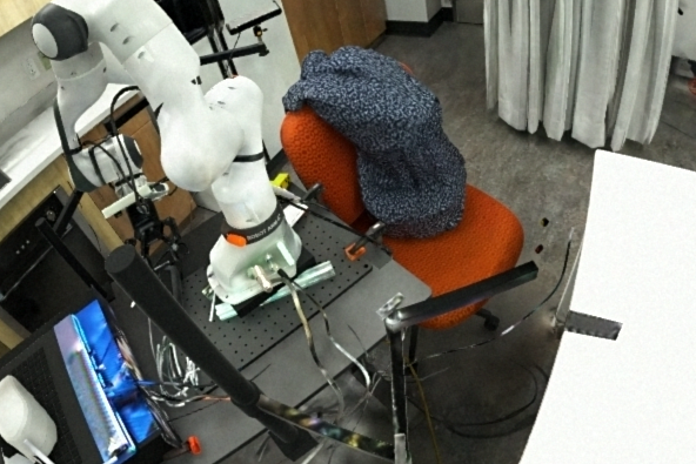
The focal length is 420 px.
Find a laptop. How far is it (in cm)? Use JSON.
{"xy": [68, 369], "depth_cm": 69.1}
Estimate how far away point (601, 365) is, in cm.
57.0
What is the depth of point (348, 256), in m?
0.921
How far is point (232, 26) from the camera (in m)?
1.147
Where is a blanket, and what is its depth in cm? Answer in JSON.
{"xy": [376, 116], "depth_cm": 104.4}
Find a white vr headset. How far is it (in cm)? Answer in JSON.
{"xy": [14, 399], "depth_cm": 54.5}
